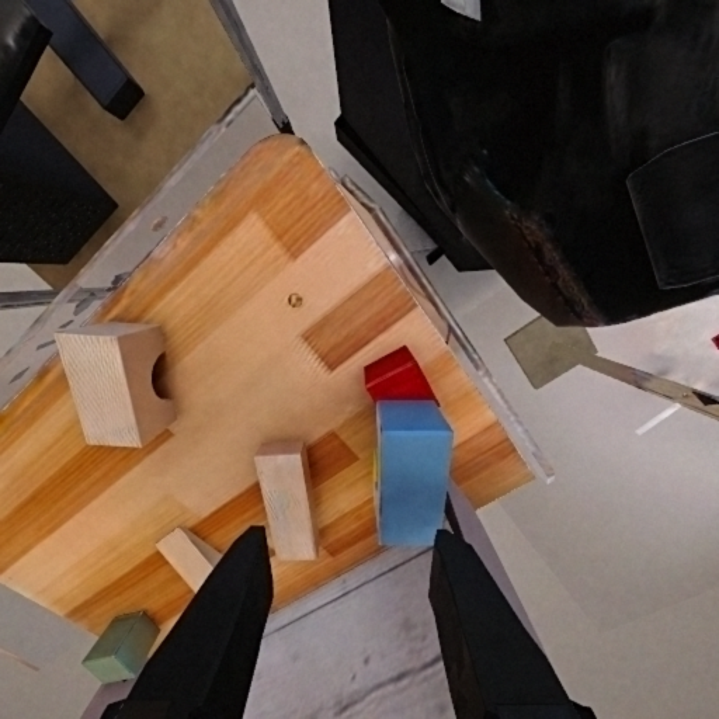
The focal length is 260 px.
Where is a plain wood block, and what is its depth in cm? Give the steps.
Location: (292, 537)
Edges: (264, 505), (313, 497)
Apparent size = sqrt((313 - 264)^2 + (505 - 497)^2) = 50 px
Real size ≈ 3.1 cm
Distance = focal length * real size / apparent size = 260 * 3.1 / 50 = 16.1 cm
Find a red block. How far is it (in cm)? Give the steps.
Location: (398, 377)
Edges: (373, 401), (423, 375)
Apparent size = sqrt((423 - 373)^2 + (401 - 375)^2) = 56 px
Real size ≈ 2.8 cm
Distance = focal length * real size / apparent size = 260 * 2.8 / 56 = 13.0 cm
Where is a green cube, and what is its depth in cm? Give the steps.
Location: (131, 649)
Edges: (102, 632), (143, 661)
Apparent size = sqrt((143 - 102)^2 + (661 - 632)^2) = 50 px
Real size ≈ 4.1 cm
Distance = focal length * real size / apparent size = 260 * 4.1 / 50 = 21.3 cm
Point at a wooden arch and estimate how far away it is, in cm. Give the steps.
Location: (127, 413)
Edges: (106, 323), (129, 446)
Apparent size = sqrt((129 - 106)^2 + (446 - 323)^2) = 125 px
Real size ≈ 6.6 cm
Distance = focal length * real size / apparent size = 260 * 6.6 / 125 = 13.7 cm
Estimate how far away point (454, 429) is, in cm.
17.0
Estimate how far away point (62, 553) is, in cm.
20.5
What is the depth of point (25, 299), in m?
0.430
